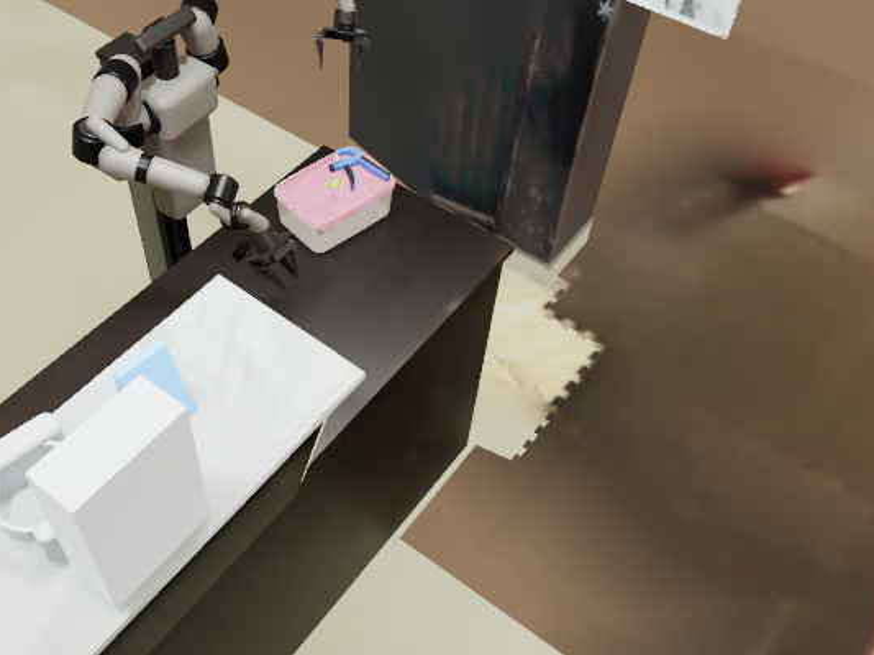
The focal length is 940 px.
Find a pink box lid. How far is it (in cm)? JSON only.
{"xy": [310, 184], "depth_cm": 228.4}
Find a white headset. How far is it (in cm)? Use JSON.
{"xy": [27, 444], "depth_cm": 147.2}
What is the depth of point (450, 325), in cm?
225.0
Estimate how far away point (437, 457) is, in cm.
277.1
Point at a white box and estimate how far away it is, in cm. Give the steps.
Pixel: (136, 522)
Edges: (62, 548), (193, 435)
Size in the image = √((193 - 62)² + (548 - 435)²) = 173 px
Physical size ≈ 24.3 cm
Depth = focal length · physical size / size in the image = 940 · 24.3 / 173 = 132.0 cm
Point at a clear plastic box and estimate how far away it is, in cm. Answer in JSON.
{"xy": [312, 237], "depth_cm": 224.6}
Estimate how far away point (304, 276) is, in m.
2.24
